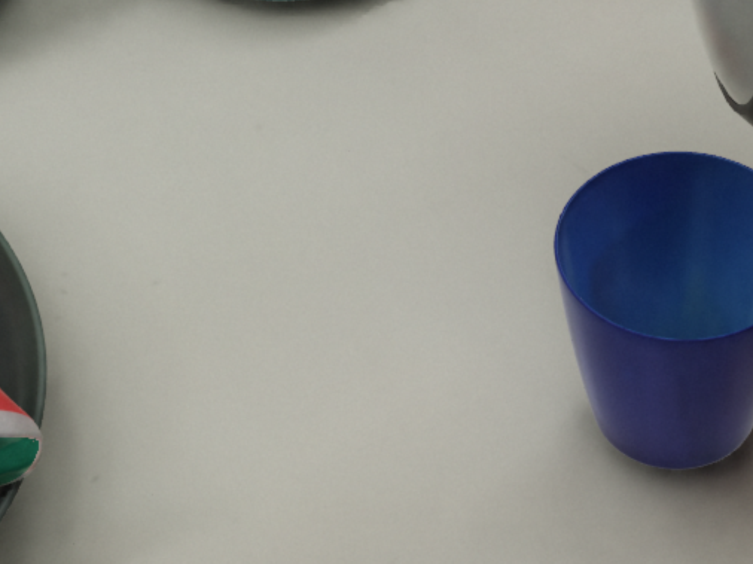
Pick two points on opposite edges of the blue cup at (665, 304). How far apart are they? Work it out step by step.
Actual size ≈ 9.8 cm
Opposite edges: (623, 453), (708, 155)
Apparent size = sqrt((708 - 623)^2 + (453 - 155)^2) = 310 px
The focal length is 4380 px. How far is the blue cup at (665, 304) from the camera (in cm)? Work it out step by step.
Distance = focal length * actual size / apparent size = 4380 * 9.8 / 310 = 138.5 cm
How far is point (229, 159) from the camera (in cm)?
148.0
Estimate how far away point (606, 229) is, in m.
1.374
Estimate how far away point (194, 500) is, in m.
1.380
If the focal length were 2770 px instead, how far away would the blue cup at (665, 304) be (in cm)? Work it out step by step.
Distance = focal length * actual size / apparent size = 2770 * 9.8 / 310 = 87.6 cm
